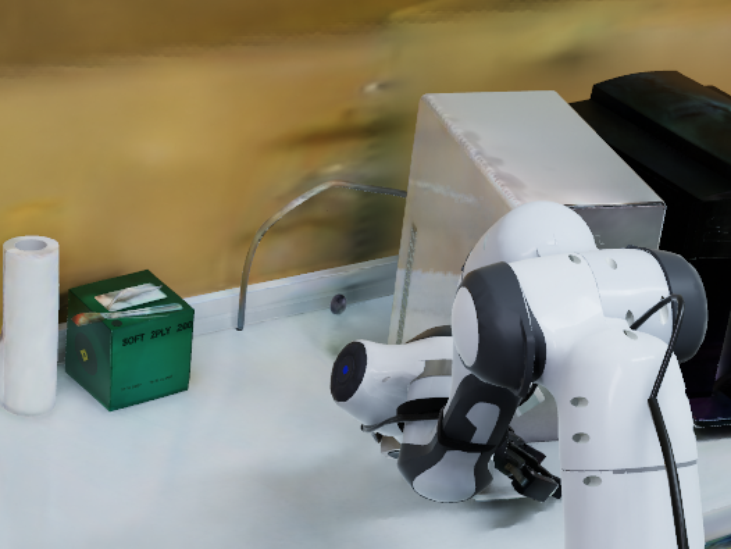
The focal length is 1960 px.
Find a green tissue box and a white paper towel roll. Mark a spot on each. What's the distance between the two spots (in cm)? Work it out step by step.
Green tissue box: pixel (109, 345), depth: about 233.6 cm
White paper towel roll: pixel (29, 374), depth: about 232.1 cm
Gap in the image plane: about 9.8 cm
Depth gap = 233.6 - 232.1 = 1.5 cm
Total distance = sqrt(gap in the image plane^2 + depth gap^2) = sqrt(9.8^2 + 1.5^2) = 9.9 cm
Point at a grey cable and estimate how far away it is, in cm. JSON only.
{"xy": [392, 191], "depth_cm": 256.5}
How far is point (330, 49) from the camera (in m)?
2.51
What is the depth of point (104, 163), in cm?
240.3
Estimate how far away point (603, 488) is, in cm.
154.4
